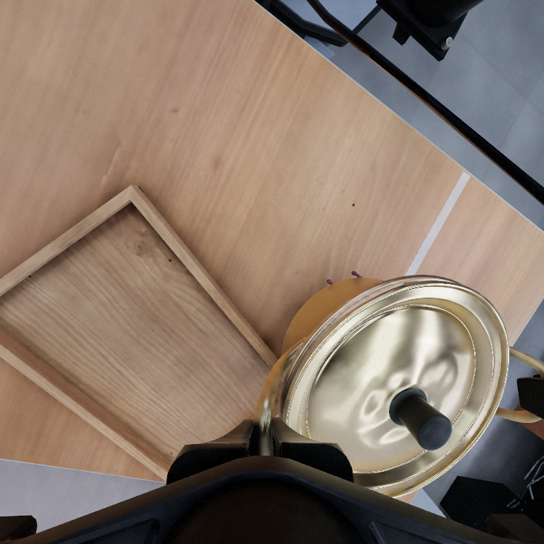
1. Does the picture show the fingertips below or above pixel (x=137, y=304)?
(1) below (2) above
(1)
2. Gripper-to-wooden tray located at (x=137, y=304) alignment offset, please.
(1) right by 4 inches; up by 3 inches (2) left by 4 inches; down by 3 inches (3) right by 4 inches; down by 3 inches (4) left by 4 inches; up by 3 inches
(4)
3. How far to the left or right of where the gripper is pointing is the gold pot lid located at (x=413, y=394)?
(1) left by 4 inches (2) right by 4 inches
(2)
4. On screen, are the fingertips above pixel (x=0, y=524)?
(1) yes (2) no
(1)
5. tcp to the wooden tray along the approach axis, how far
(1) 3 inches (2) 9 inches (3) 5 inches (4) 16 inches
(1)
